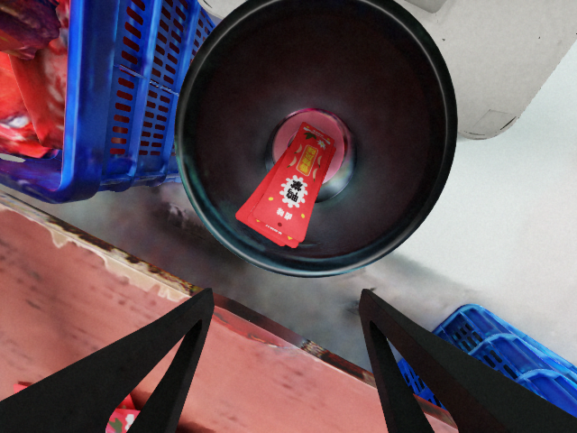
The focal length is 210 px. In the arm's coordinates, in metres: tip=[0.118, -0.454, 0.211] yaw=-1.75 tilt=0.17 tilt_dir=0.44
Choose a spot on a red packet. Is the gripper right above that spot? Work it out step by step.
Red packet: at (298, 177)
Spot straight below the gripper: (302, 218)
Gap right in the image ≈ -0.010 m
Gap up in the image ≈ 0.048 m
Image right, in the arm's axes = (cos(yaw), sin(yaw)) = (cos(-1.75), sin(-1.75)) = (-0.178, -0.984)
Image up, in the arm's axes = (-sin(yaw), cos(yaw)) = (0.984, -0.178)
Move = gap right × image right + gap up × image up = -0.010 × (-0.178, -0.984) + 0.048 × (0.984, -0.178) = (0.049, 0.001) m
New position = tip + move = (0.118, -0.454) + (0.049, 0.001) = (0.167, -0.453) m
Length of the move = √(0.049² + 0.001²) = 0.049 m
Lined up (within 0.02 m)? 0.049 ≥ 0.02, so no
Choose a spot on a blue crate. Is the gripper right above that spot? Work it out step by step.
Blue crate: at (84, 128)
Spot straight below the gripper: (302, 218)
Gap right in the image ≈ -0.320 m
Gap up in the image ≈ 0.105 m
Image right, in the arm's axes = (cos(yaw), sin(yaw)) = (cos(-1.75), sin(-1.75)) = (-0.178, -0.984)
Image up, in the arm's axes = (-sin(yaw), cos(yaw)) = (0.984, -0.178)
Move = gap right × image right + gap up × image up = -0.320 × (-0.178, -0.984) + 0.105 × (0.984, -0.178) = (0.160, 0.296) m
New position = tip + move = (0.118, -0.454) + (0.160, 0.296) = (0.278, -0.158) m
Length of the move = √(0.160² + 0.296²) = 0.336 m
Lined up (within 0.02 m)? 0.336 ≥ 0.02, so no
